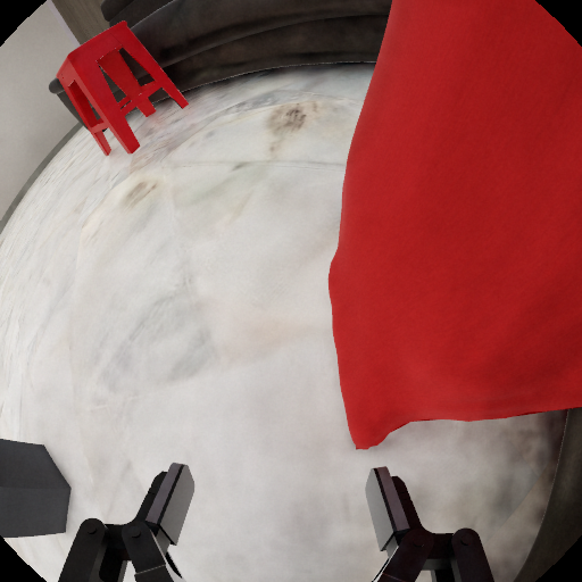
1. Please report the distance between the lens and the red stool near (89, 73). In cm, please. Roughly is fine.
Looks like 43 cm.
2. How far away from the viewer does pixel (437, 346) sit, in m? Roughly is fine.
Around 0.09 m.
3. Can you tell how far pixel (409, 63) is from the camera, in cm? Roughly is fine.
6 cm.
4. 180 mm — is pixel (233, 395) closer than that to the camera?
no
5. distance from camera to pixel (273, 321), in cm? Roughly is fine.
The depth is 31 cm.
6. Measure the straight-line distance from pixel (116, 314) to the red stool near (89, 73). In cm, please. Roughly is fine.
I'd say 80 cm.
